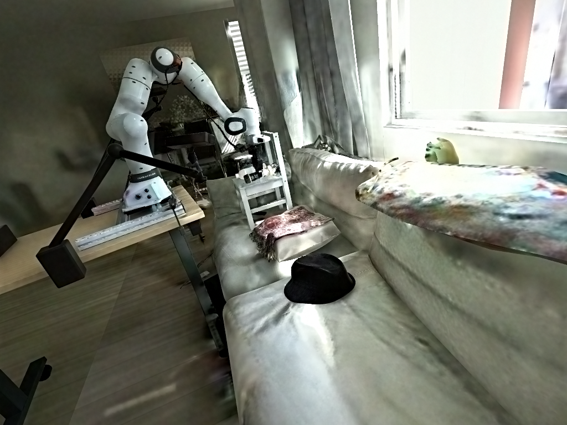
Query: Is the white chair at <258, 188> set back farther from the camera than the red patterned fringed cloth at <290, 227>?
Result: yes
Query: Compared with the beige cushion at <305, 244>, is the black hat at <320, 283> closer to the camera?
Result: yes
Query: Okay, pixel <297, 237> versus pixel <186, 250>: which one's closer to the camera?
Result: pixel <297, 237>
Query: please estimate depth for pixel <302, 232>
Result: 118.1 cm
Query: What's the distance to pixel <66, 244> from the camera position?
Result: 87.6 cm
Query: Which is the more faraway one, pixel <450, 206> or pixel <2, 227>?
Result: pixel <2, 227>
